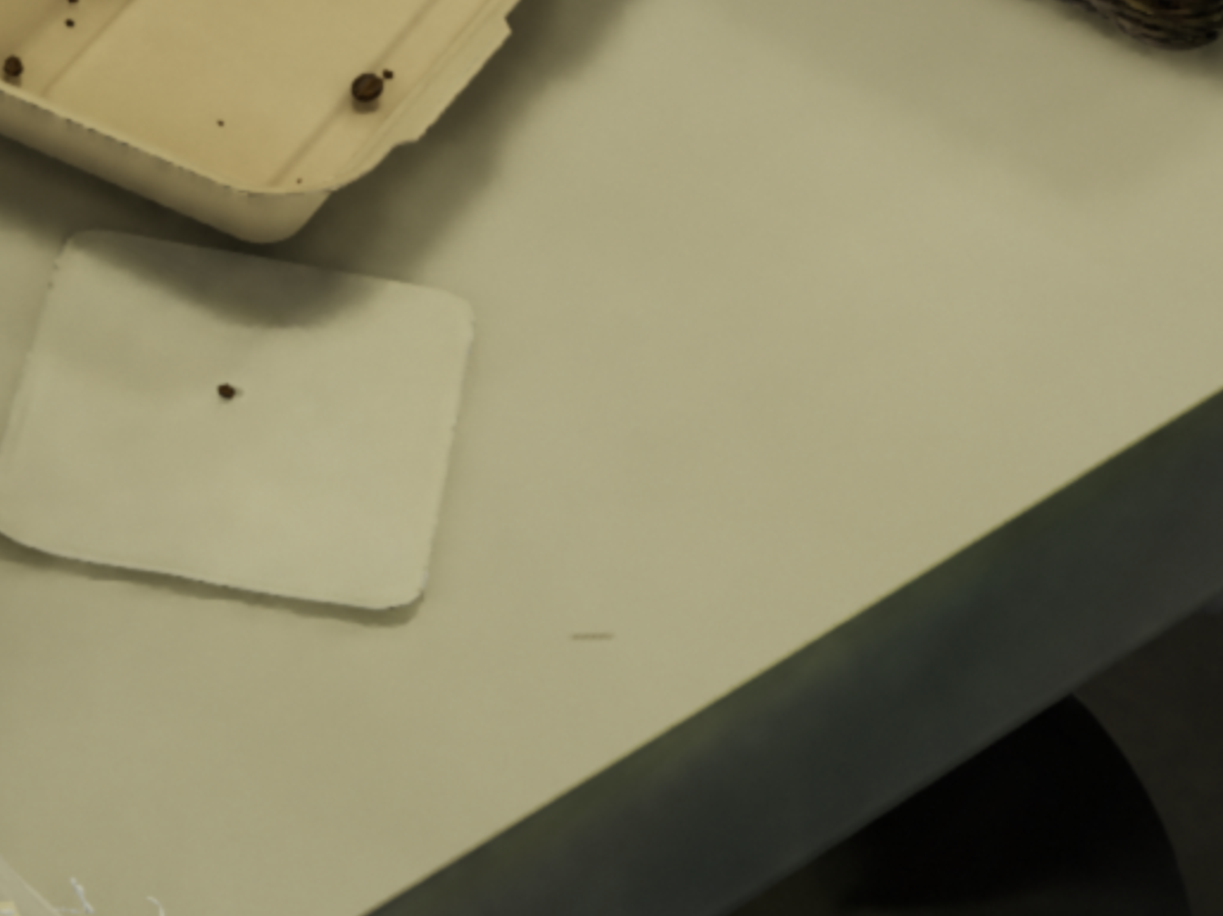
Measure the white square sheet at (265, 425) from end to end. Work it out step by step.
Physical span ~ 12.1 cm
Opposite edges: (19, 381), (449, 459)
Span in pixels = sqrt((449 - 19)**2 + (459 - 381)**2) = 437 px
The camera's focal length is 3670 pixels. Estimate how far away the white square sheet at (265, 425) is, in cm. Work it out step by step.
Distance from the camera = focal length * physical span / span in pixels = 3670 * 12.1 / 437 = 101.6 cm
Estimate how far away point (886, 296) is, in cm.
106.0
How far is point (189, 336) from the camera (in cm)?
103.8
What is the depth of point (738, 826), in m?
1.023
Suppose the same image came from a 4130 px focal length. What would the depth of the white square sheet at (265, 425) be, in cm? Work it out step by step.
Distance from the camera = focal length * physical span / span in pixels = 4130 * 12.1 / 437 = 114.4 cm
